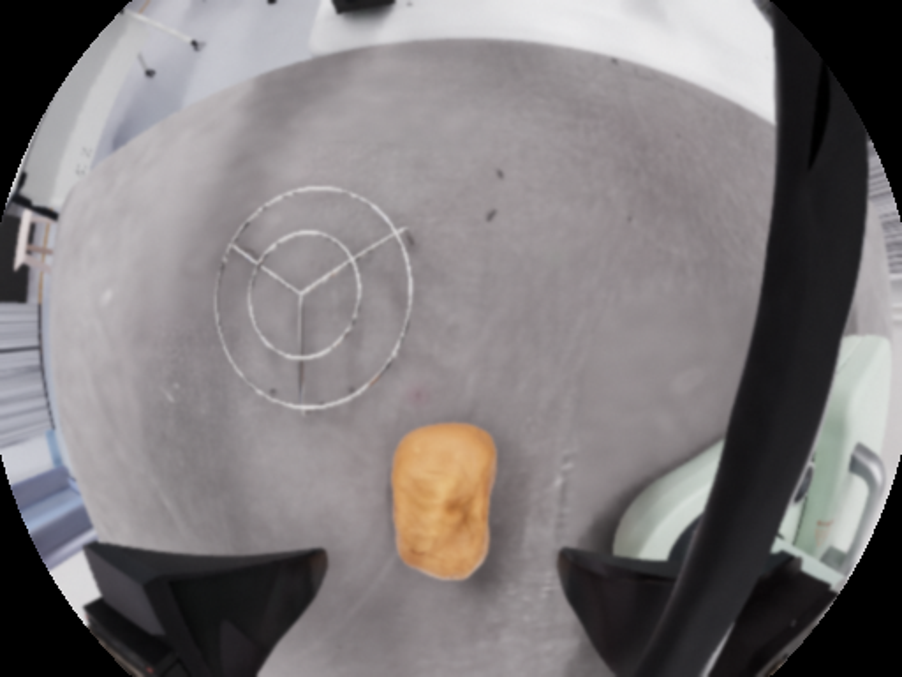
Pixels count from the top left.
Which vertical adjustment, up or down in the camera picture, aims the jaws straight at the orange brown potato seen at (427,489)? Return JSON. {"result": "up"}
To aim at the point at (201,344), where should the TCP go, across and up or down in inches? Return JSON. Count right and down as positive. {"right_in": -6.5, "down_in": -3.4}
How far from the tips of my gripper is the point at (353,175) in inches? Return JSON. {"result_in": 7.8}
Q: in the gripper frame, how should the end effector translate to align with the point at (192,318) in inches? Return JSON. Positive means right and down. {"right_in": -6.8, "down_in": -4.1}
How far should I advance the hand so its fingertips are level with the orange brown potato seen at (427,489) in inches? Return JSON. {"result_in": 1.0}
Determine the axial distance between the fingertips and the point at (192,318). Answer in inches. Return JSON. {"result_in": 2.4}
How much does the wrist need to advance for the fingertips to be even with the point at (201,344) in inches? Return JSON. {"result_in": 2.5}
